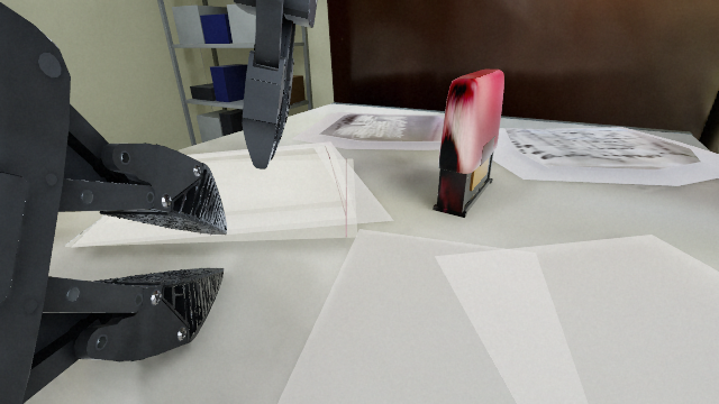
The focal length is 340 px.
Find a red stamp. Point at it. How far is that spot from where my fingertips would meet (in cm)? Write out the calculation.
Where the fingertips would meet: at (217, 251), depth ≈ 19.3 cm
Red stamp: at (469, 91), depth ≈ 21.1 cm
Ahead = object depth - fingertip depth = 21.1 - 19.3 = 1.8 cm
Right of the fingertips ≈ 14.7 cm
Down from the fingertips ≈ -9.5 cm
Total distance = √(ahead² + right² + down²) = √(1.8² + 14.7² + (-9.5)²) = 17.6 cm
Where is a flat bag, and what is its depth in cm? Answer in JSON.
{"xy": [320, 157], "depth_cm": 34.6}
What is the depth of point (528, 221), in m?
0.239
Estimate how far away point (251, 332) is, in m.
0.154
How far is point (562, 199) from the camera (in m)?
0.270
